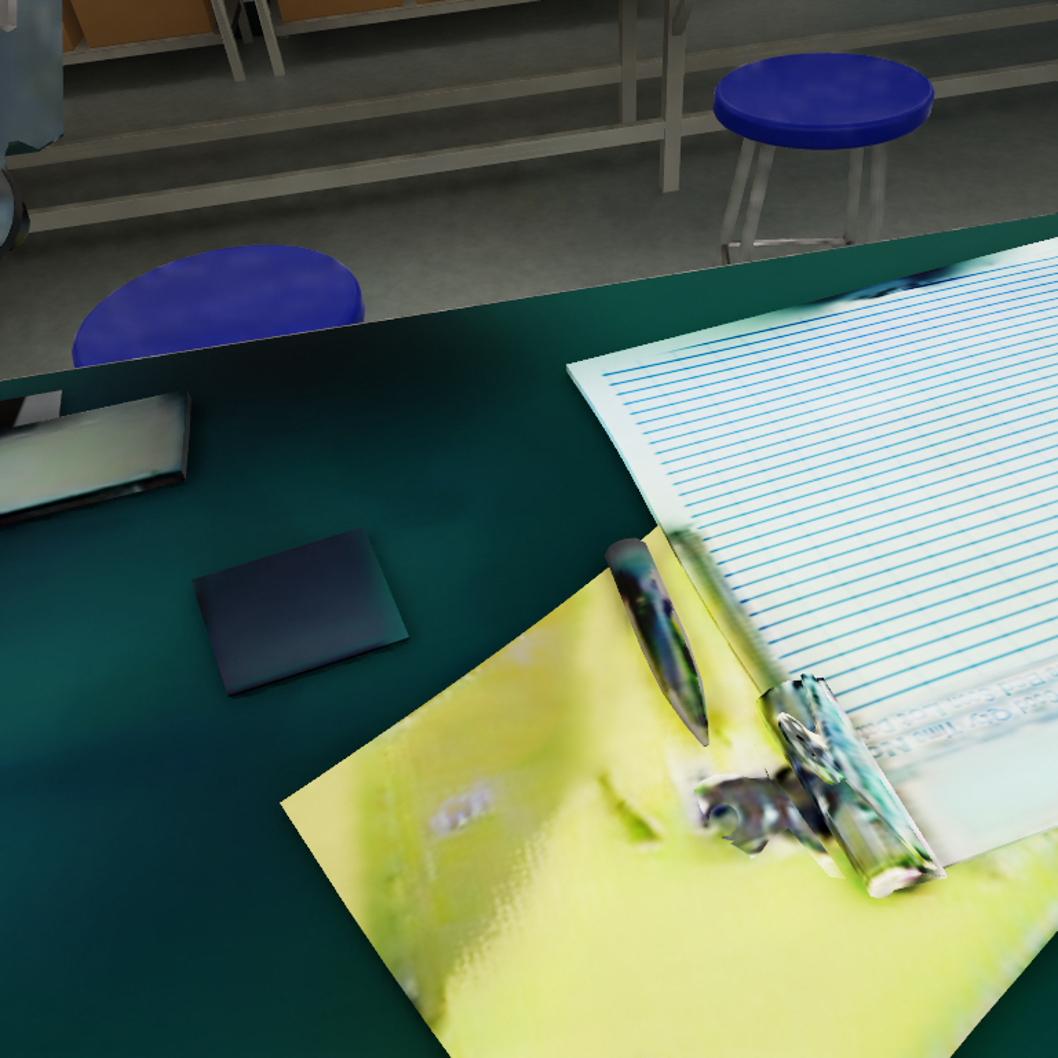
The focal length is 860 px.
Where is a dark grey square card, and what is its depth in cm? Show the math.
Location: (259, 638)
Endpoints: (209, 638), (387, 582)
Size in pixels = sqrt((387 - 209)**2 + (638 - 582)**2) = 187 px
Actual size ~ 5.7 cm
Distance = focal length * actual size / size in pixels = 860 * 5.7 / 187 = 26.2 cm
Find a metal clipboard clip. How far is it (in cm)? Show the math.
Location: (889, 842)
Endpoints: (782, 683), (909, 886)
Size in pixels = sqrt((909 - 782)**2 + (886 - 683)**2) = 239 px
Actual size ~ 5.5 cm
Distance = focal length * actual size / size in pixels = 860 * 5.5 / 239 = 19.8 cm
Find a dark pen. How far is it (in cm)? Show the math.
Location: (686, 696)
Endpoints: (641, 652), (685, 633)
Size in pixels = sqrt((685 - 641)**2 + (652 - 633)**2) = 48 px
Actual size ~ 1.4 cm
Distance = focal length * actual size / size in pixels = 860 * 1.4 / 48 = 25.1 cm
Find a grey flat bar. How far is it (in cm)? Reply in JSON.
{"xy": [120, 445], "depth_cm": 33.0}
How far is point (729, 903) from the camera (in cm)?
19.7
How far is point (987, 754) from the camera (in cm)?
21.5
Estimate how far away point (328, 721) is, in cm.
24.3
